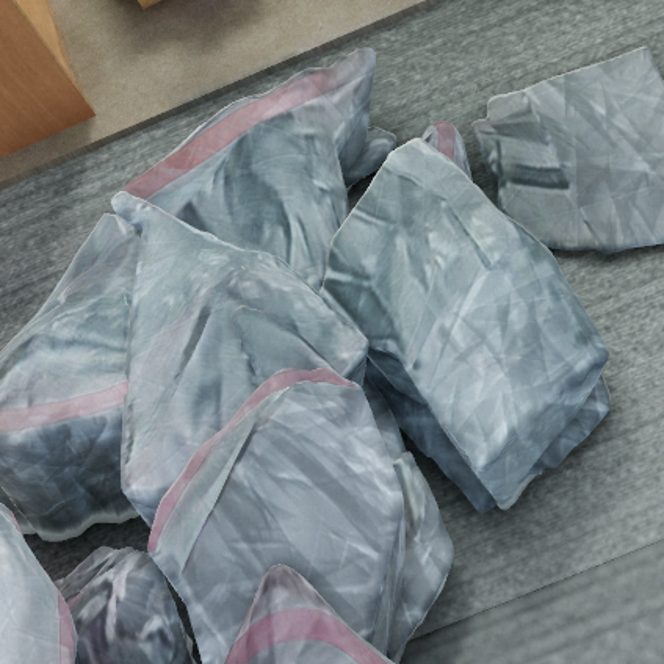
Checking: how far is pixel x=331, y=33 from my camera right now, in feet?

8.8 ft

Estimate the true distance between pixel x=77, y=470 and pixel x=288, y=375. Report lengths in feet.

1.0 ft

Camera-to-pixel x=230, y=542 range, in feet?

7.1 ft

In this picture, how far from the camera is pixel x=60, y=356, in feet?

7.7 ft

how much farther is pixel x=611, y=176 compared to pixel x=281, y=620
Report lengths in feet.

1.2 ft

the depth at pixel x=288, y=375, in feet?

7.4 ft

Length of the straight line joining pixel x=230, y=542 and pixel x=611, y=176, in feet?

2.0 ft

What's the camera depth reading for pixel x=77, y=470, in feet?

7.9 ft

